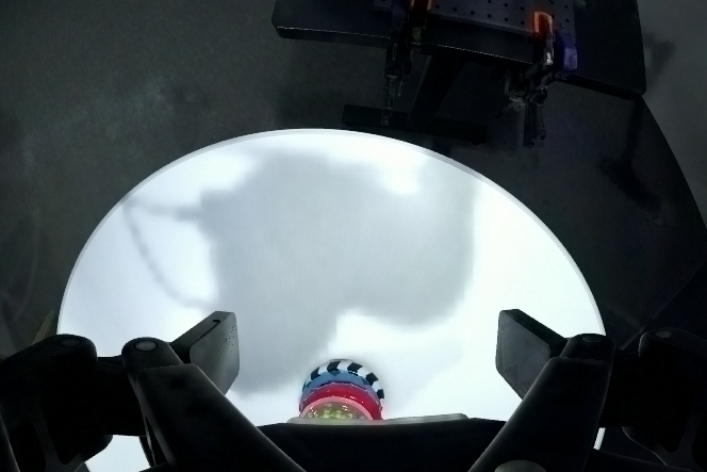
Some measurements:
sideways offset of the clear ring located at <322, 404> from fingertips (millimetres) = 37 to the left
forward gripper travel left to the clear ring located at <322, 404> (millimetres) = 235
the spot at pixel <393, 278> lateral displacement from the fingertips (millimetres) = 45 to the right
distance, fingertips to the spot at pixel <493, 255> (millimetres) = 370
forward gap from fingertips along the approach axis to the spot at pixel <457, 270> (millimetres) = 329
the spot at pixel <457, 270> left/right of gripper = right
